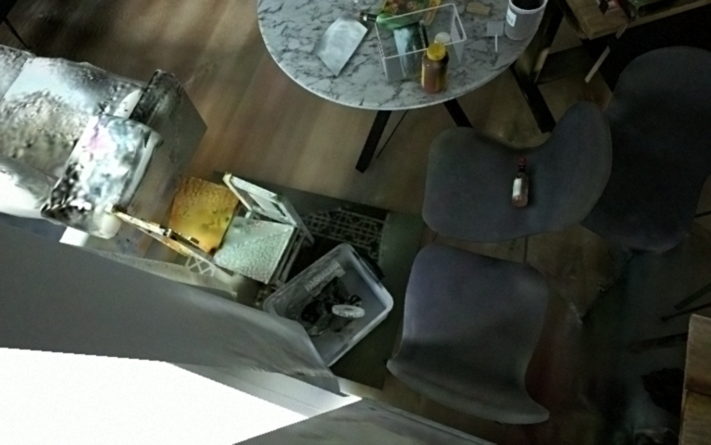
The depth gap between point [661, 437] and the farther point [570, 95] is 2.1 feet.
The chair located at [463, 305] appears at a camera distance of 4.7 feet.
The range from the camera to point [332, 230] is 6.8 feet.
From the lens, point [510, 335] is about 4.5 feet away.
